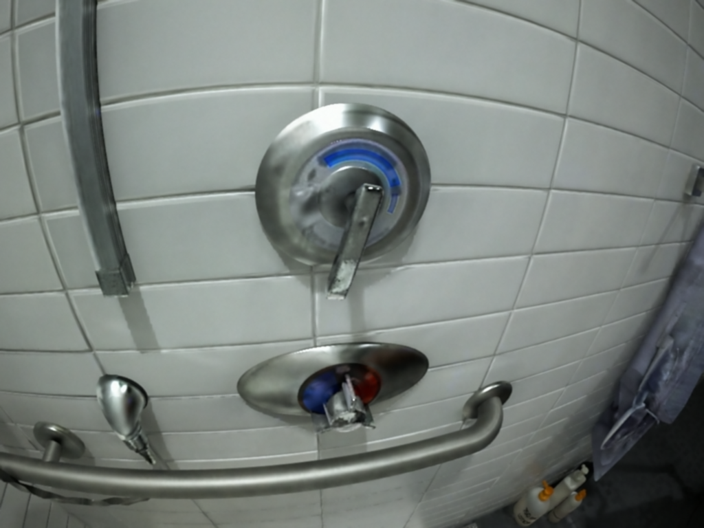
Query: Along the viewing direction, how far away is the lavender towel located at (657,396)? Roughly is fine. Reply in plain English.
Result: Somewhere near 19 inches.
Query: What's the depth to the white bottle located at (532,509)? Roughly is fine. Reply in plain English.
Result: Maybe 35 inches.
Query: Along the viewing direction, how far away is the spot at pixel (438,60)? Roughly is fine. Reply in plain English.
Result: Somewhere near 9 inches.
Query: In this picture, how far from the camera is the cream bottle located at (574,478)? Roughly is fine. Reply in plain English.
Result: 34 inches or so.
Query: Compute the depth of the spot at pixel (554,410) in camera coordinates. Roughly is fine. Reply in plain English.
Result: Depth: 23 inches.
